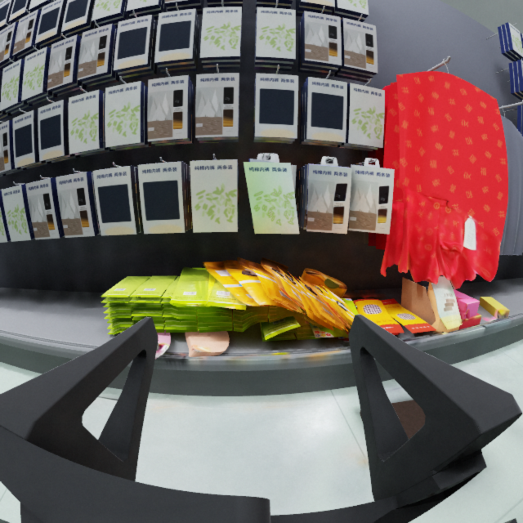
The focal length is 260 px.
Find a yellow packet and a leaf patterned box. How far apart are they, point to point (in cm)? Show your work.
Yellow packet: pixel (413, 326), depth ~ 70.8 cm
Leaf patterned box: pixel (275, 195), depth ~ 69.8 cm
Offset across the image ~ 57.6 cm
Depth offset = 70.8 - 69.8 = 1.0 cm
Straight-line distance = sqrt(offset across the image**2 + depth offset**2) = sqrt(57.6**2 + 1.0**2) = 57.6 cm
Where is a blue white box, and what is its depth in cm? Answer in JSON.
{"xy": [364, 209], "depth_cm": 74.0}
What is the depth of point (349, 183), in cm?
70.9
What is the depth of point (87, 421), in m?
0.50
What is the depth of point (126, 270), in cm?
101.0
